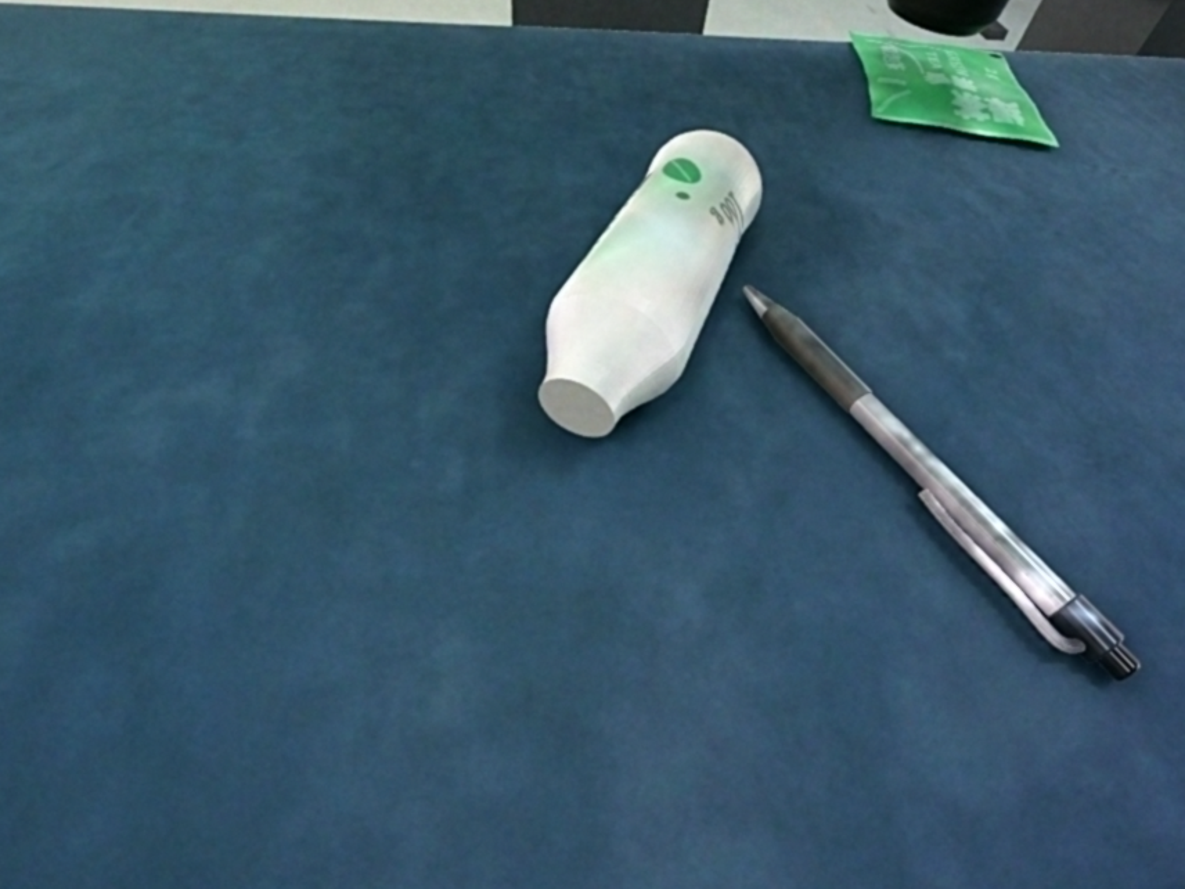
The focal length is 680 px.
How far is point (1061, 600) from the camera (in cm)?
16.4
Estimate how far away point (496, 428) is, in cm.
18.8
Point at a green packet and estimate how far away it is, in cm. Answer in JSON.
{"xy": [991, 93], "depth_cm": 35.1}
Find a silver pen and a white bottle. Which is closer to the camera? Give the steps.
Silver pen: at (1069, 622), depth ≈ 16.1 cm
White bottle: at (706, 209), depth ≈ 20.2 cm
Compare the depths: 16.1 < 20.2
Answer: silver pen
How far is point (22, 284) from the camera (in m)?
0.202
